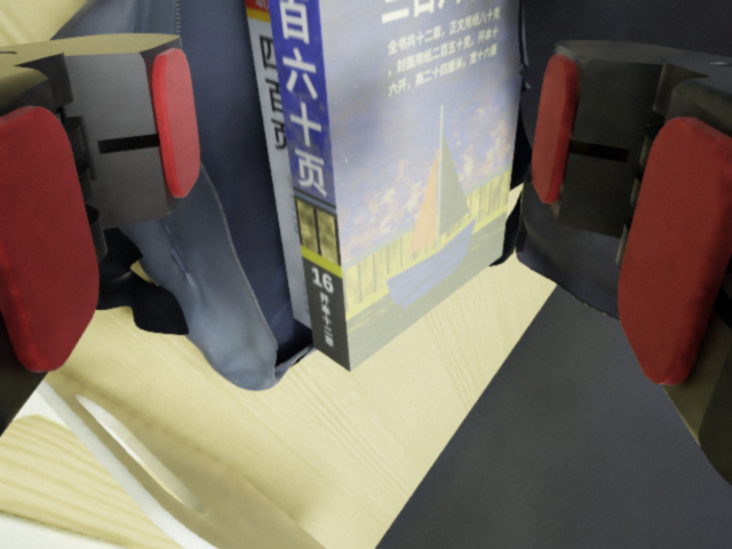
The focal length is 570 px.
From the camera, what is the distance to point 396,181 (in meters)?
0.294

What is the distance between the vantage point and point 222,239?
0.287 meters

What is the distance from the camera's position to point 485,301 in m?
0.606

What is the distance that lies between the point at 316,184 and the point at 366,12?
0.079 meters

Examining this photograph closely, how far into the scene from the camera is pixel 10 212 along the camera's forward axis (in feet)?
0.225

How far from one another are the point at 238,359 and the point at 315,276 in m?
0.063

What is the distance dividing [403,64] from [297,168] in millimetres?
70

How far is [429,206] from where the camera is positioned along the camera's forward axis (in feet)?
1.069

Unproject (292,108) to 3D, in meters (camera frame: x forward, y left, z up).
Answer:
(0.257, 0.034, 0.076)

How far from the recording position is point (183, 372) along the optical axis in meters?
0.326

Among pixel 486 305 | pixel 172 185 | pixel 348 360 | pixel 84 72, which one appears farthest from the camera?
pixel 486 305

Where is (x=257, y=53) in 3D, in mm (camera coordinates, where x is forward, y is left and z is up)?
(271, 52, 106)

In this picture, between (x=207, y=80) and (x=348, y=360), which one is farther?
(x=348, y=360)

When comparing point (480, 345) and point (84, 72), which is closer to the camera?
point (84, 72)

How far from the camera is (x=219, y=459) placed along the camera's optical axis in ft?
1.242

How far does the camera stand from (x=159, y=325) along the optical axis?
0.275m

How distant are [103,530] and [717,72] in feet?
1.187
